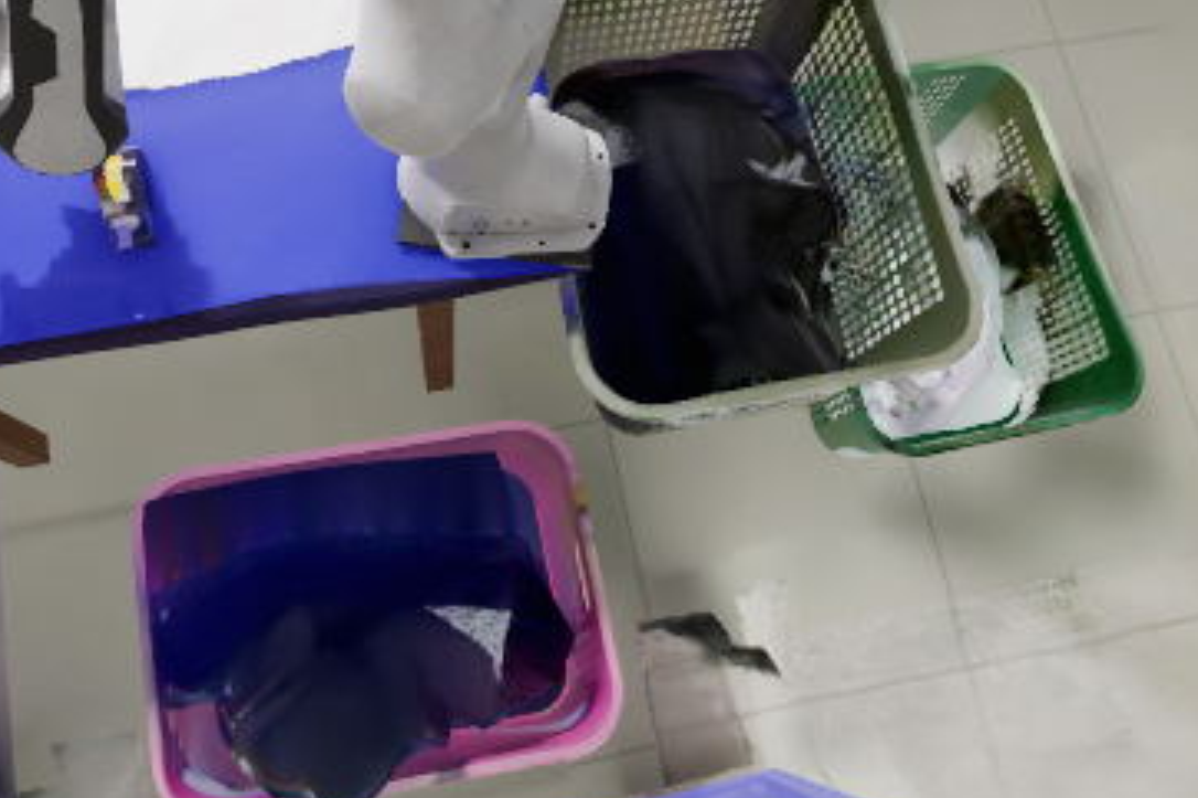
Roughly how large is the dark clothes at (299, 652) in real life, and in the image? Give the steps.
Physical size ≈ 50.8 cm
Opposite edges: (155, 677), (562, 609)
Apparent size = √((562 - 155)² + (677 - 609)²) = 413 px
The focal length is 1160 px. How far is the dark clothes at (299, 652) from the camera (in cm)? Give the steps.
Distance from the camera = focal length · physical size / apparent size = 1160 · 50.8 / 413 = 142.7 cm
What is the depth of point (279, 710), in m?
1.295
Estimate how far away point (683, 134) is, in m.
1.515
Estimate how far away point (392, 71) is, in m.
0.829
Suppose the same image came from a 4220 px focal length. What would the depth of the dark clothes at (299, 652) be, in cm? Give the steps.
Distance from the camera = focal length · physical size / apparent size = 4220 · 50.8 / 413 = 519.1 cm
